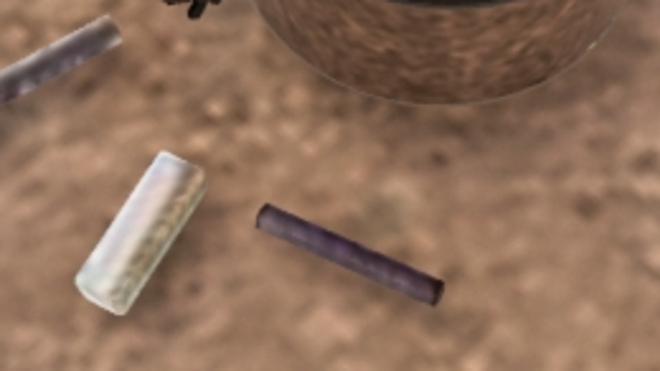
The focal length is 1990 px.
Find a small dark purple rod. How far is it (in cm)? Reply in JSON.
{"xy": [338, 245], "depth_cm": 26.7}
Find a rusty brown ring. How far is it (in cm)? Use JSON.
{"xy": [453, 49], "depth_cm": 26.6}
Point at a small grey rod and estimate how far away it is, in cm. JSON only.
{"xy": [87, 39], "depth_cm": 28.1}
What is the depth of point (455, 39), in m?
0.264
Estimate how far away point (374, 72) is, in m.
0.274
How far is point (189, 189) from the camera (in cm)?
26.9
